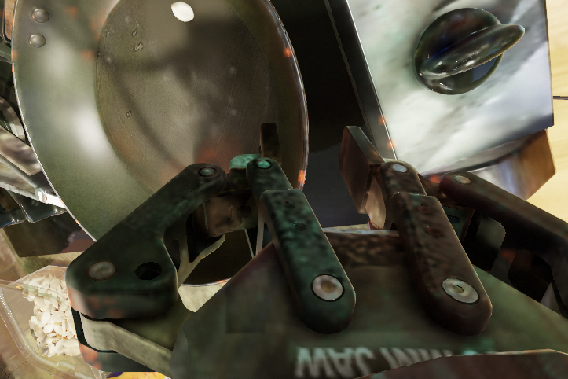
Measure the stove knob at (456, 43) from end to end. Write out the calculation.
Actual span ≈ 4.7 cm
Edge pixels: (429, 22), (494, 73)
Apparent span = √((494 − 429)² + (73 − 22)²) = 83 px
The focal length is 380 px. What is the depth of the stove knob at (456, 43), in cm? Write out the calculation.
Distance = focal length × actual span ÷ apparent span = 380 × 4.7 ÷ 83 = 21.5 cm
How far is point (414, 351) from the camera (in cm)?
6.9
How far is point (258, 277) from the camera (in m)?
0.084
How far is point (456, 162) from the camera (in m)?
0.233
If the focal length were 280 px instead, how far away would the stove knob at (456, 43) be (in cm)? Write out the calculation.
Distance = focal length × actual span ÷ apparent span = 280 × 4.7 ÷ 83 = 15.9 cm
